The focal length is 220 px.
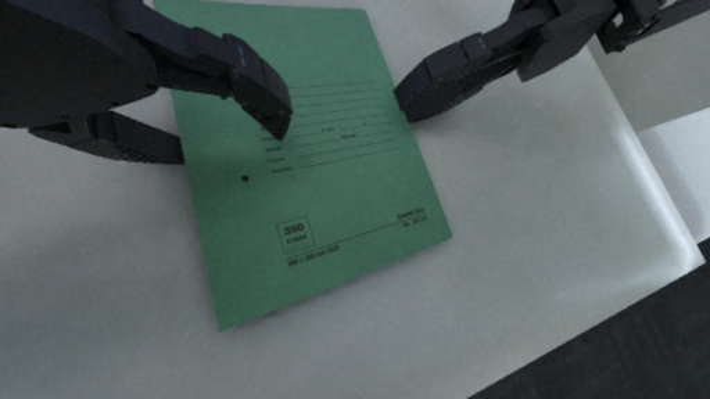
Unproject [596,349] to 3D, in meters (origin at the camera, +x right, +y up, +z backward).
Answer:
(1.250, -0.777, -1.127)

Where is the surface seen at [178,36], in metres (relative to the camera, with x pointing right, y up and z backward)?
(-0.086, 0.079, -0.106)

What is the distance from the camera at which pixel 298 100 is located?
0.841ft

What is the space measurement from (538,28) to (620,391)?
185.7cm

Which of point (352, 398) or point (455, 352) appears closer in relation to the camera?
point (352, 398)

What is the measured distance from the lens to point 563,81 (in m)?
0.392

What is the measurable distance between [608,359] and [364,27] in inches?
73.62

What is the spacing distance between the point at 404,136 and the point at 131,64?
255mm

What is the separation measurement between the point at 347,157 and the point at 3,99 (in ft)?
0.700

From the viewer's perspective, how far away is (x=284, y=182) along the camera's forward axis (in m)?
0.227

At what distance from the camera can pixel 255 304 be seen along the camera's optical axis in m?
0.192

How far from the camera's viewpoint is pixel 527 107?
0.357 m

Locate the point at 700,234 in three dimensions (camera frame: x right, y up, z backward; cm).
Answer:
(69.8, -7.1, -44.0)

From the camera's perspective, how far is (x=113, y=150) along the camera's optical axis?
165mm

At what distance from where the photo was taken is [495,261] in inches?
10.98

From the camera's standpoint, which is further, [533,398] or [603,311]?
[533,398]

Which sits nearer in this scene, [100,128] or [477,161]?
[100,128]

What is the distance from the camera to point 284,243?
0.212 meters

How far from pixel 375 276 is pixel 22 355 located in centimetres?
29.6

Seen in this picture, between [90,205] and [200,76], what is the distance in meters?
0.195

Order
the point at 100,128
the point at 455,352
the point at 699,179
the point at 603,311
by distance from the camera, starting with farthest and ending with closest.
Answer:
the point at 699,179
the point at 603,311
the point at 455,352
the point at 100,128

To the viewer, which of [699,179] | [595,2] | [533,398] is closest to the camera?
[595,2]

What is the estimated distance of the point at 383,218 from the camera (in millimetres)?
249
